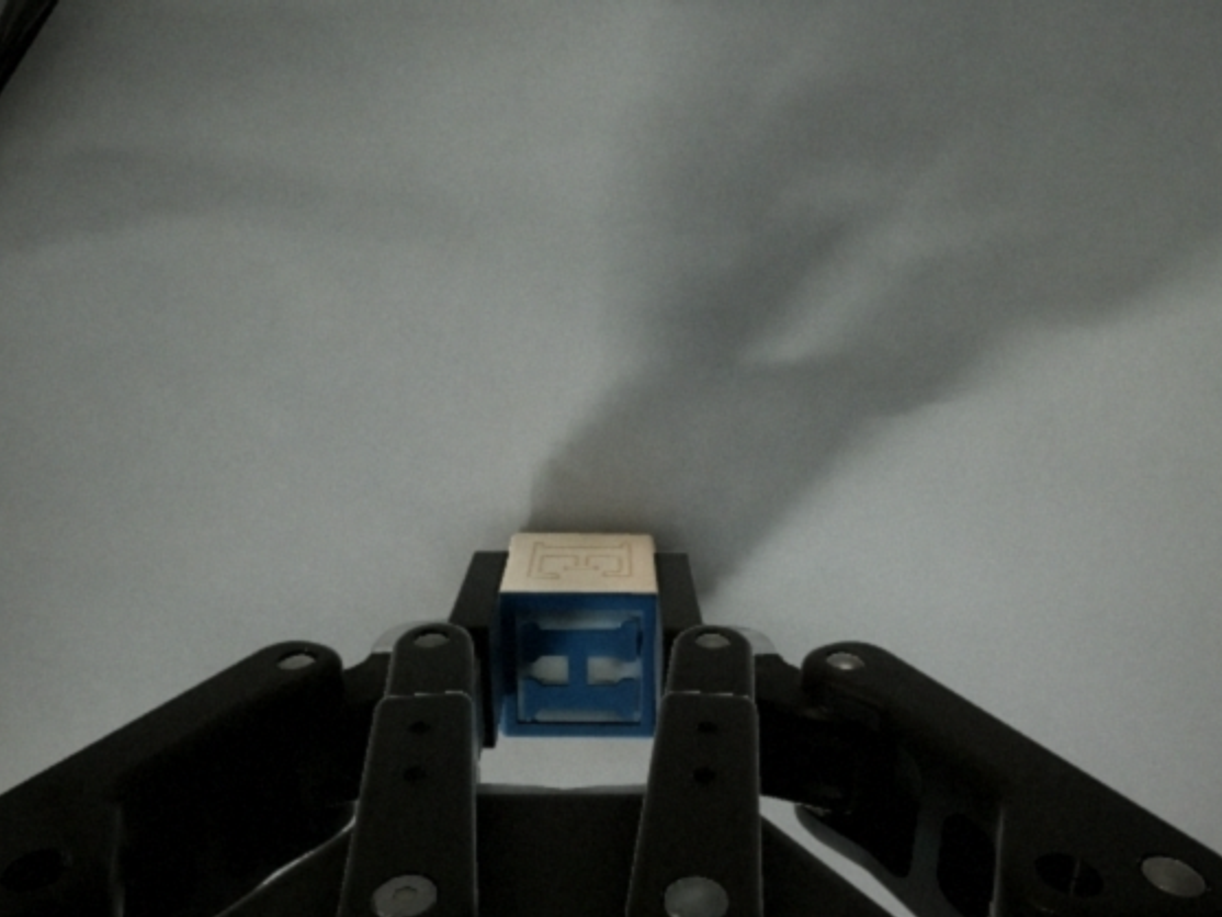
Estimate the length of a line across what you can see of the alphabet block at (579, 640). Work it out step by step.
True size ~ 4.0 cm
Edge pixels: (579, 533), (579, 736)
Size in the image = 736 - 533 = 203 px
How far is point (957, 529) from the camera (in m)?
0.186
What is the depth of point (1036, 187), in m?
0.166
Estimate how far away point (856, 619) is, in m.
0.192
